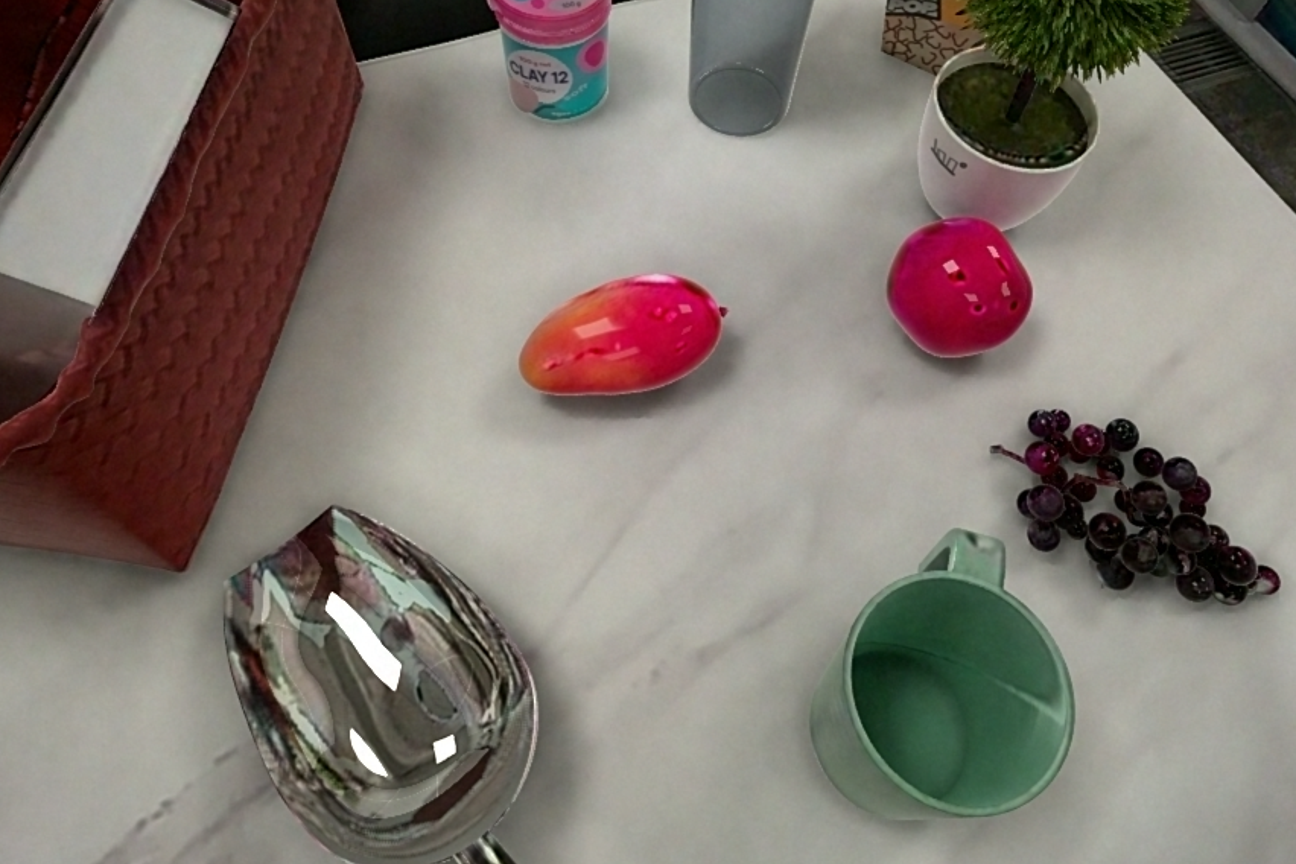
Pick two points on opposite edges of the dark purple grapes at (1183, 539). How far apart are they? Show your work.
Actual size ≈ 14.1 cm
Endpoints: (1025, 453), (1277, 590)
Size in pixels = √((1277 − 1025)² + (590 − 453)²) = 287 px
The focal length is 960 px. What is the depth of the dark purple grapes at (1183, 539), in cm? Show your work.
Distance = focal length × actual size / size in pixels = 960 × 14.1 / 287 = 47.2 cm
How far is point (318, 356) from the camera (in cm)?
54.4
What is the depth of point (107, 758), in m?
0.433
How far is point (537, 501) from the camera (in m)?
0.507
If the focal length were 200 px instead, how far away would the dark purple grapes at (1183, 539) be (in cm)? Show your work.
Distance = focal length × actual size / size in pixels = 200 × 14.1 / 287 = 9.8 cm
